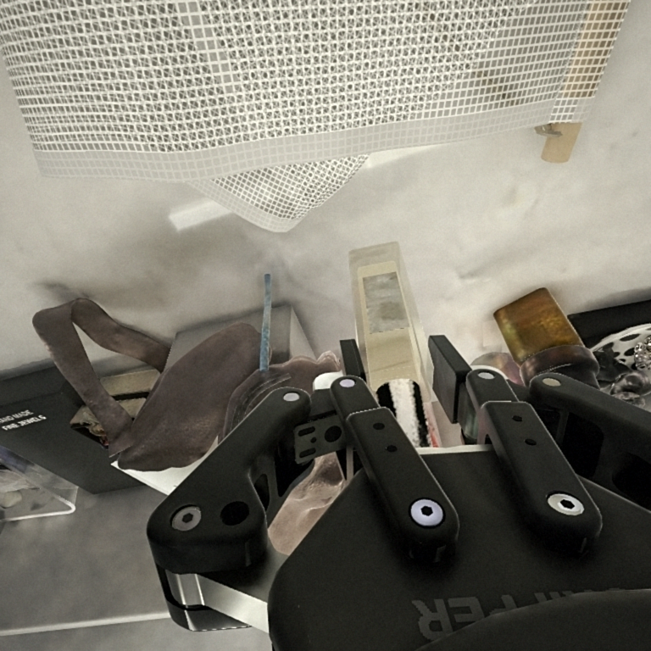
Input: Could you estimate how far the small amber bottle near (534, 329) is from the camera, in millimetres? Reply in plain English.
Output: Roughly 270 millimeters from the viewpoint.
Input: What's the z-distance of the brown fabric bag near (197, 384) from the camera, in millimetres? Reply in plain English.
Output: Its depth is about 222 millimeters.
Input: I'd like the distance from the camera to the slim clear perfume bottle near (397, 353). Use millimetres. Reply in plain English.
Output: Roughly 150 millimeters.
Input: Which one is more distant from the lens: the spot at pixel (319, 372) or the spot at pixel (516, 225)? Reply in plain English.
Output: the spot at pixel (516, 225)
